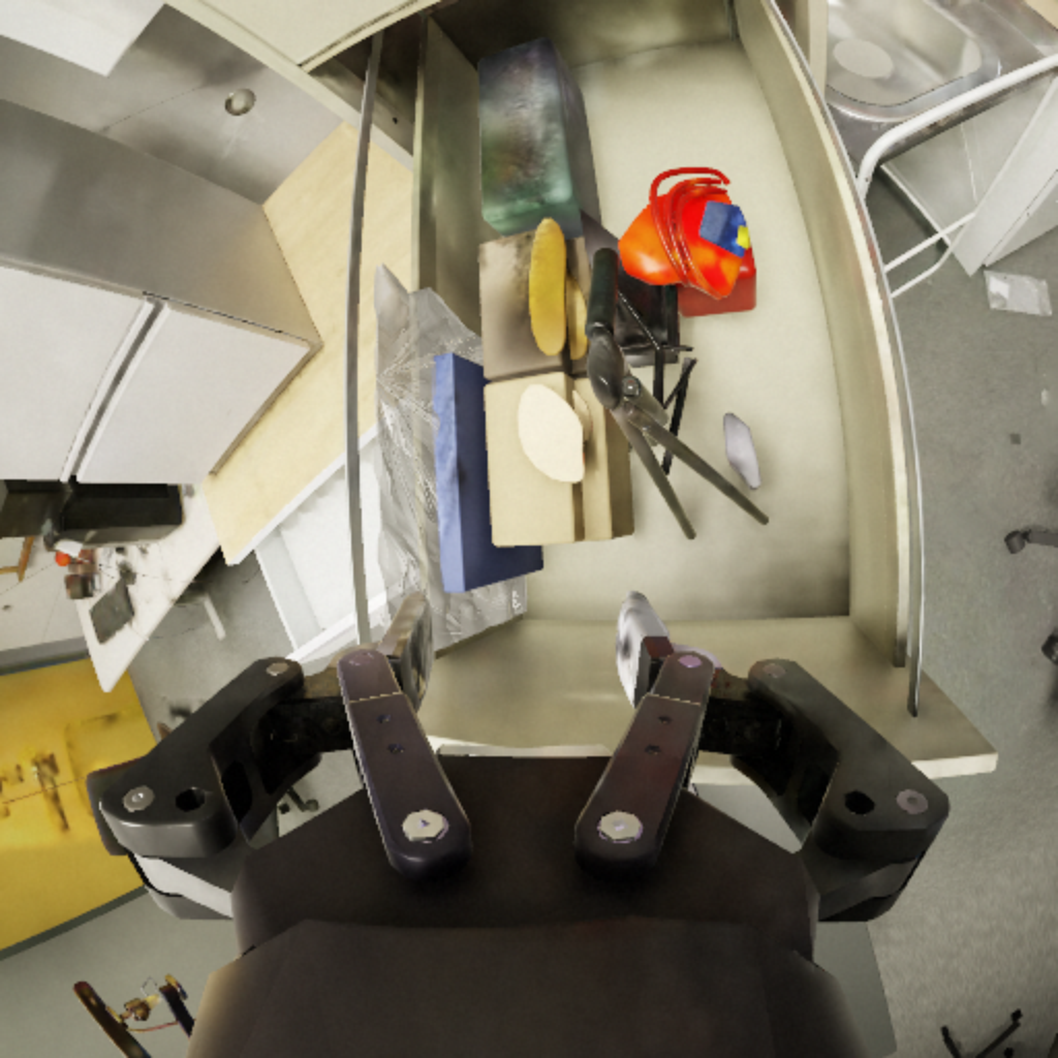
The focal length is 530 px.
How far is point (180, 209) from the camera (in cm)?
64.4
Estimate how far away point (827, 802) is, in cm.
6.6
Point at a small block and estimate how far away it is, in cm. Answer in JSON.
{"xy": [744, 455], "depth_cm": 36.0}
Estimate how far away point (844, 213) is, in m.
0.259
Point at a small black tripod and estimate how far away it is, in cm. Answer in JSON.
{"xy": [639, 416], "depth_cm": 28.5}
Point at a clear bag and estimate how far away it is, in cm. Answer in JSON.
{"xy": [426, 534], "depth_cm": 36.8}
